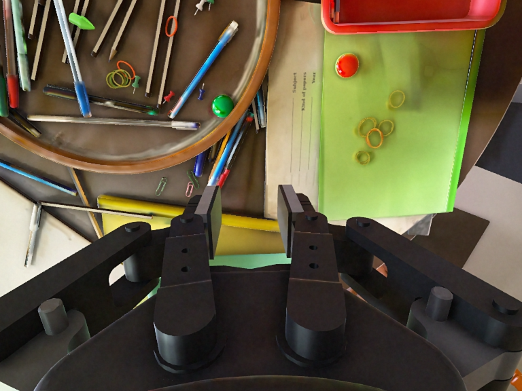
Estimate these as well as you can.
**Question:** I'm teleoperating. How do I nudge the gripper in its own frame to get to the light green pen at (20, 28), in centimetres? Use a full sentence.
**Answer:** Move the gripper 27.3 cm left, 11.5 cm up and 28.3 cm forward.

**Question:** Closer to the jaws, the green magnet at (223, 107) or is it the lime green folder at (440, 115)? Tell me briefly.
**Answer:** I'd say the green magnet.

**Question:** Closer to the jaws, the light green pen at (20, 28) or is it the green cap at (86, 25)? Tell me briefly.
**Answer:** I'd say the green cap.

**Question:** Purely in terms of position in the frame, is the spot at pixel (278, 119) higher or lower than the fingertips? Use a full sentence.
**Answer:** In the frame, the spot at pixel (278, 119) appears higher than the fingertips.

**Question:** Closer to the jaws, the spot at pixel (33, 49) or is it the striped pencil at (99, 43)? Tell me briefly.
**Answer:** I'd say the striped pencil at (99, 43).

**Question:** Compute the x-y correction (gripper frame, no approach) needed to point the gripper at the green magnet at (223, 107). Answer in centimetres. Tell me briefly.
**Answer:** The gripper should go 3.2 cm left and 2.2 cm up.

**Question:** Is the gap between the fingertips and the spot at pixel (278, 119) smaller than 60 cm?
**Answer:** Yes

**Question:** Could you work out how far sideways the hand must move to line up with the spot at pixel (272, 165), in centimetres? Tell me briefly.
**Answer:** For the spot at pixel (272, 165): 3.6 cm right.

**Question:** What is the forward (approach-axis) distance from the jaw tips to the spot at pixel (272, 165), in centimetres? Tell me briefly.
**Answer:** Roughly 29.4 cm ahead of the tips.

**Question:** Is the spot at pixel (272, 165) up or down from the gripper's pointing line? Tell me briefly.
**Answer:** Move down.

